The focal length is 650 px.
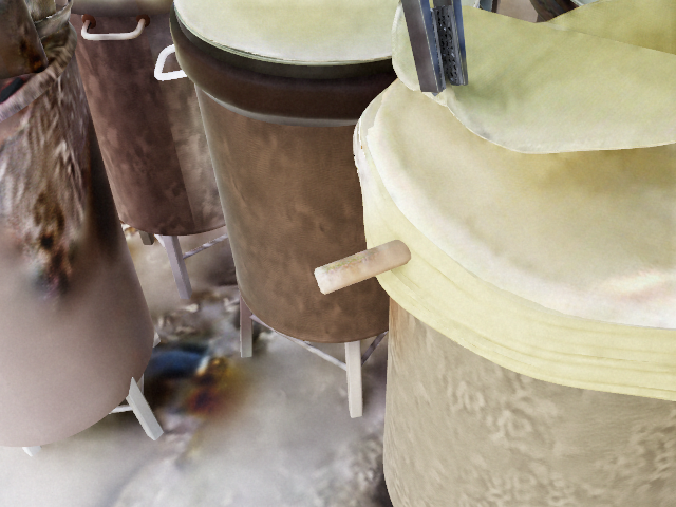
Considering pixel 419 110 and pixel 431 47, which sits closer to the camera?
pixel 431 47

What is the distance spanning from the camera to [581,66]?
1.352 ft

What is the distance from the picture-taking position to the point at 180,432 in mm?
1294

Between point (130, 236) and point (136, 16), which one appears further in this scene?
point (130, 236)

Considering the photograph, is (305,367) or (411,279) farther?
(305,367)

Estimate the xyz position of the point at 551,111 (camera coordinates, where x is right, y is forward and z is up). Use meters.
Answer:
(0.133, 0.400, 0.088)

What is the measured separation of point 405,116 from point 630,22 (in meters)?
0.243

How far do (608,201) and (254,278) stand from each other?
0.713m

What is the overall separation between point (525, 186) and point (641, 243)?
0.303 ft

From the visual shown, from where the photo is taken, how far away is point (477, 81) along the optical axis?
1.465 feet

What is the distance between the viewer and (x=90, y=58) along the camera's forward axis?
1.101m

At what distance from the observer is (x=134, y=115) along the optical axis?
116.8cm

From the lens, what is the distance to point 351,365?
3.896 ft

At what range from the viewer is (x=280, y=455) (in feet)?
4.107

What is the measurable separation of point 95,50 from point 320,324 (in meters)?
0.598

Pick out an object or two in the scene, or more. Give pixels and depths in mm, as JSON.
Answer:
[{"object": "large brown cylinder", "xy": [271, 66], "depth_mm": 732}]

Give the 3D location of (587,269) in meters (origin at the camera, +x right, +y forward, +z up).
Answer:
(0.166, 0.429, -0.011)

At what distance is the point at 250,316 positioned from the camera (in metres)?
1.320
